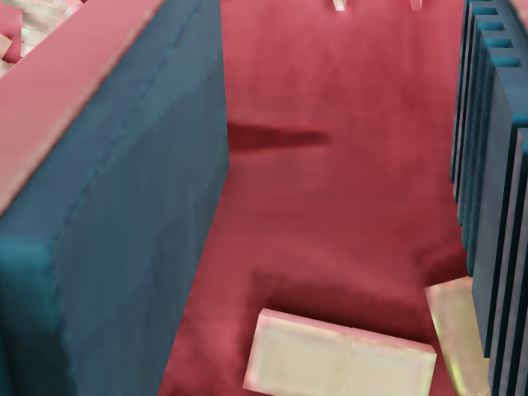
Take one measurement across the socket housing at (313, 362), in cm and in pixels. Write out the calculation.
Real size ≈ 2.4 cm
Edge pixels: (251, 348), (429, 388)
Size in the image = sqrt((429 - 251)^2 + (388 - 348)^2) = 182 px
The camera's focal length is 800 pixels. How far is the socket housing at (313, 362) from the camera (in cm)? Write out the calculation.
Depth = focal length * real size / size in the image = 800 * 2.4 / 182 = 10.5 cm
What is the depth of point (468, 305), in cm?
10.5
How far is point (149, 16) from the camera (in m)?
0.064
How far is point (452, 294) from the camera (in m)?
0.105
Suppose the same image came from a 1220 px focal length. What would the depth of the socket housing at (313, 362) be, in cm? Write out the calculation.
Depth = focal length * real size / size in the image = 1220 * 2.4 / 182 = 16.1 cm
